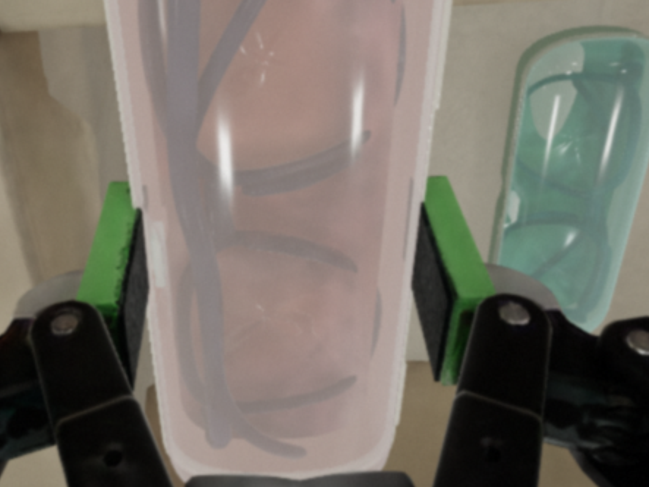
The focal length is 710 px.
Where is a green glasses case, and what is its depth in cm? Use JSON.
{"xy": [582, 233], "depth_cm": 31.1}
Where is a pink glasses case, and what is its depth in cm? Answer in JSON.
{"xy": [303, 253], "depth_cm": 13.2}
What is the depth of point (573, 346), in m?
0.12
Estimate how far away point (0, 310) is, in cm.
24.5
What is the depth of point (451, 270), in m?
0.13
